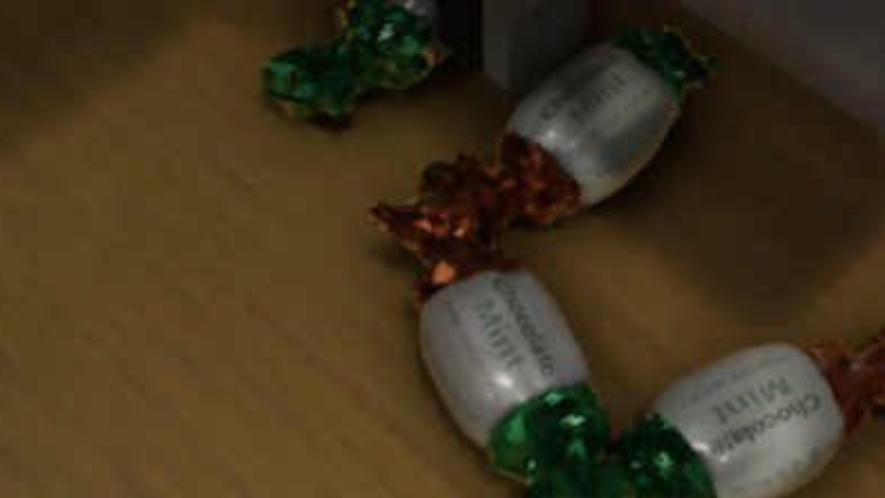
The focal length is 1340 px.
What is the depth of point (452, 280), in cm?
17.8
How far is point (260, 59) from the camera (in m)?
0.214
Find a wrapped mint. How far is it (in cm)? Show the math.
Position in the image: (588, 157)
Opposite edges: (536, 85), (629, 178)
Apparent span = sqrt((629 - 536)**2 + (178 - 85)**2) = 132 px
Actual span ~ 1.9 cm
Distance = focal length * actual span / apparent span = 1340 * 1.9 / 132 = 19.3 cm
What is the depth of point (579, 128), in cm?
19.1
